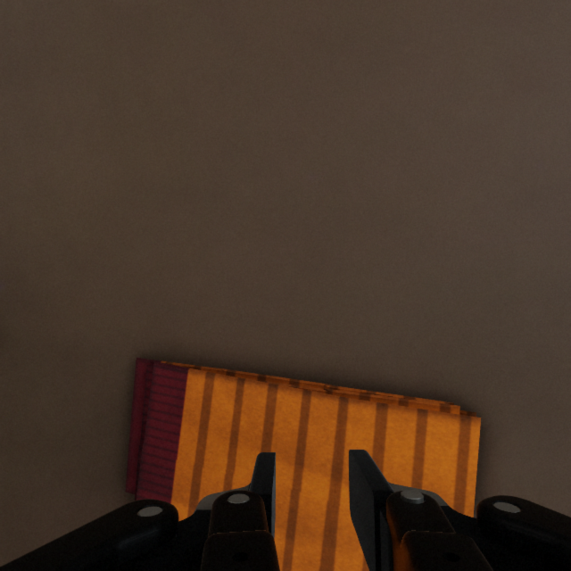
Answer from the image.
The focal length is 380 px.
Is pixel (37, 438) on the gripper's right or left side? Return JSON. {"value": "left"}
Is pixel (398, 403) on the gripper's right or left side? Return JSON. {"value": "right"}
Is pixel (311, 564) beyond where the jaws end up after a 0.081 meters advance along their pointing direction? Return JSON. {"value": true}
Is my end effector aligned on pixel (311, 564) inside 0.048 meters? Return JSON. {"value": false}
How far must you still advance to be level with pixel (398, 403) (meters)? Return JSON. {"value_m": 0.129}
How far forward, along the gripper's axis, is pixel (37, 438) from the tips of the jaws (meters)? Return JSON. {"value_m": 0.234}
